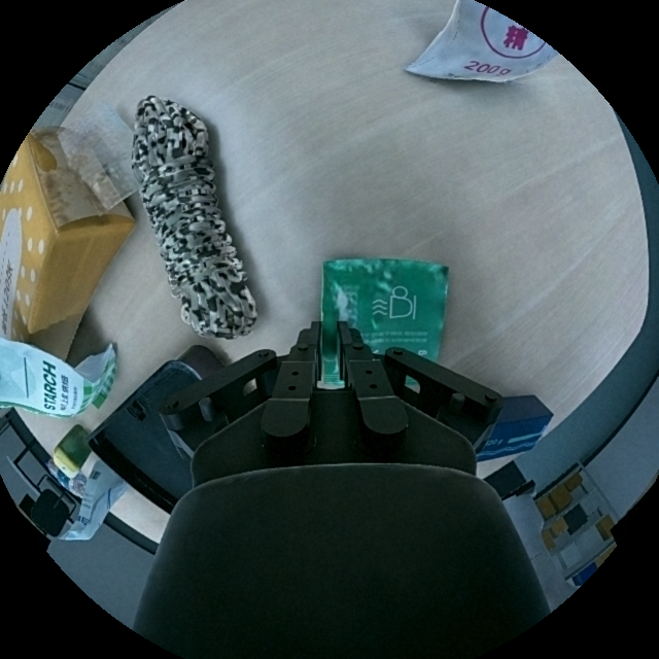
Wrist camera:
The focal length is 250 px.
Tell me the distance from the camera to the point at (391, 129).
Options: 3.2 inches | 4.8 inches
4.8 inches

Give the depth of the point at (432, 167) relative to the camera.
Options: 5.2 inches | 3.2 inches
5.2 inches

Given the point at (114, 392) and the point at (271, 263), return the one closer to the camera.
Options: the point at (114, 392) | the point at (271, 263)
the point at (271, 263)

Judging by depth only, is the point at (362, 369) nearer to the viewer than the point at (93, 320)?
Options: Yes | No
Yes

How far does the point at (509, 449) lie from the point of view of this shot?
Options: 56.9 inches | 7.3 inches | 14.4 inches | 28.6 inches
7.3 inches

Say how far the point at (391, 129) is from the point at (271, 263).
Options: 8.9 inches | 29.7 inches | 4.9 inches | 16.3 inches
4.9 inches

